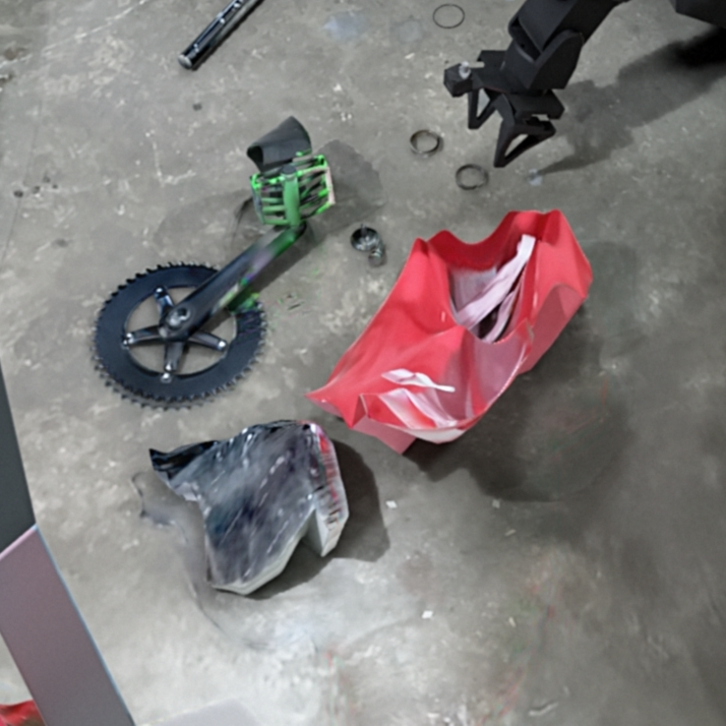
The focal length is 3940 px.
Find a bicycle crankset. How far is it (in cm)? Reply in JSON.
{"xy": [245, 339], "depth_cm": 435.3}
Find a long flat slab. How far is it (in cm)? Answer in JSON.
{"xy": [13, 596], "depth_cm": 374.0}
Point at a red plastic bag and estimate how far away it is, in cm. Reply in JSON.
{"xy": [431, 376], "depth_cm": 413.1}
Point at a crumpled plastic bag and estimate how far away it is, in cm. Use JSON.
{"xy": [253, 492], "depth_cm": 416.5}
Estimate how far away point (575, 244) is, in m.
4.29
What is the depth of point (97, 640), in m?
4.14
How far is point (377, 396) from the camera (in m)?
4.07
